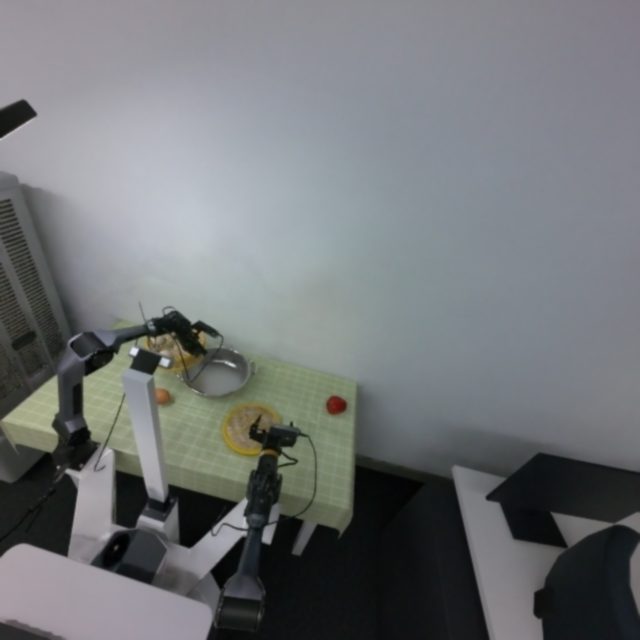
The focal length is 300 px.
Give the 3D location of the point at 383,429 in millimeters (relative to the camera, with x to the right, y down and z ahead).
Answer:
(362, 625, 1731)

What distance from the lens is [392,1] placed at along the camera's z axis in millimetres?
764

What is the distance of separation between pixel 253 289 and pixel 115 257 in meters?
0.616

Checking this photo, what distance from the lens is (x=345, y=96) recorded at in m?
0.886

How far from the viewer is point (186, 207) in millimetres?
1144

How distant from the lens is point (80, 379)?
81.2cm

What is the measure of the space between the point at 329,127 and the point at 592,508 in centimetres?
153.5

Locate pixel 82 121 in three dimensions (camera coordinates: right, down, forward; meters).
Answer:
(-0.802, -0.670, 1.023)

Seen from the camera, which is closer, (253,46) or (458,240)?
(253,46)

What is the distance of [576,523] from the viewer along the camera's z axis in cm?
118.2

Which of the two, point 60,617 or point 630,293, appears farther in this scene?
point 630,293

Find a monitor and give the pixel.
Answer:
(539,480)

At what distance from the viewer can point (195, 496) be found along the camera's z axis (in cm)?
161.4

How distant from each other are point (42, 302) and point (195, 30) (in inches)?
46.33

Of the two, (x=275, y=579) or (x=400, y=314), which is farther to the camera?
(x=275, y=579)

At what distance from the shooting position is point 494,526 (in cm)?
110.2

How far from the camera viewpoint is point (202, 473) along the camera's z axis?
1038mm

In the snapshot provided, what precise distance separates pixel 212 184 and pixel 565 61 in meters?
1.076
